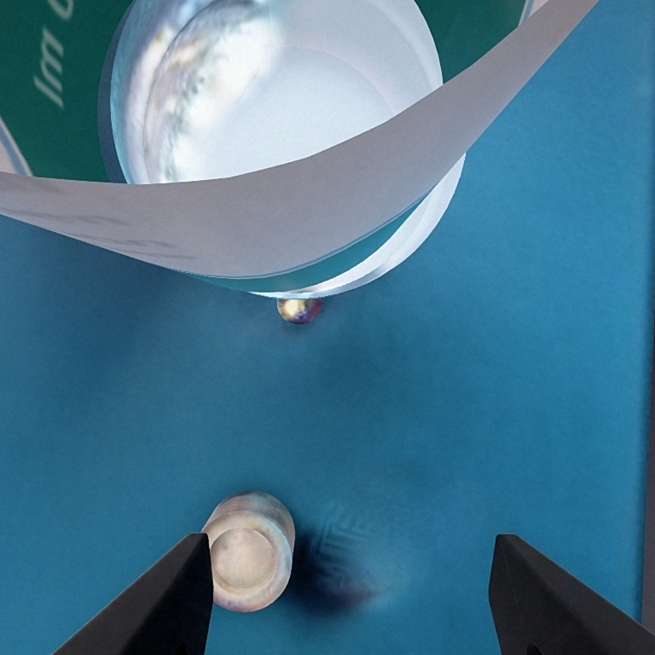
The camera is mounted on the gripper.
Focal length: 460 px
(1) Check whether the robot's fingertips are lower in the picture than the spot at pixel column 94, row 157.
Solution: Yes.
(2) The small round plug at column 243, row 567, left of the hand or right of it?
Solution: Left.
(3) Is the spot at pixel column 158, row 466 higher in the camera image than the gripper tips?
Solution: Yes.
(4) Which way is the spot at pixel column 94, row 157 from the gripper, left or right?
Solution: Left.
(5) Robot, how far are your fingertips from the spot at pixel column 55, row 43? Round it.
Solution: 4 inches.
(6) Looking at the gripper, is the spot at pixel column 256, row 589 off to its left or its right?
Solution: Left.
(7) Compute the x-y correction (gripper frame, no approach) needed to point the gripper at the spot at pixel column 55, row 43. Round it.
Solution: 2 inches left, 3 inches up.
